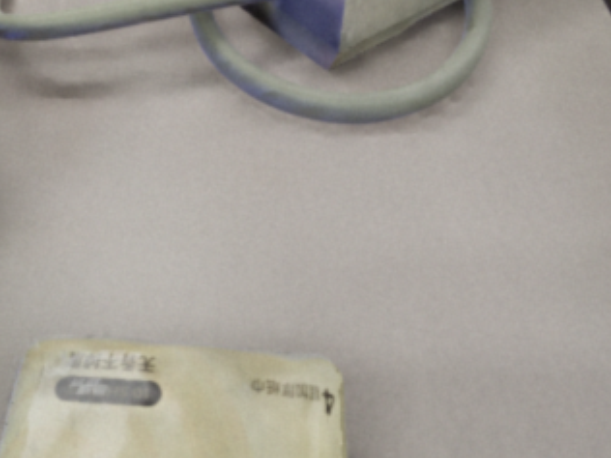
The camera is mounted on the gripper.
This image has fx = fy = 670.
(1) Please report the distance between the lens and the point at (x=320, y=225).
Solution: That's 162 millimetres.
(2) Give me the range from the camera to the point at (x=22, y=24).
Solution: That's 180 millimetres.
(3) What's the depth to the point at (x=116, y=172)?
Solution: I'd estimate 170 millimetres.
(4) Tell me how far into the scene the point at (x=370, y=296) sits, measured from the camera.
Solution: The point at (x=370, y=296) sits about 150 millimetres away.
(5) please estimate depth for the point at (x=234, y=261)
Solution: Somewhere near 154 millimetres.
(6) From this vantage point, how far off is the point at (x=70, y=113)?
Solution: Approximately 184 millimetres.
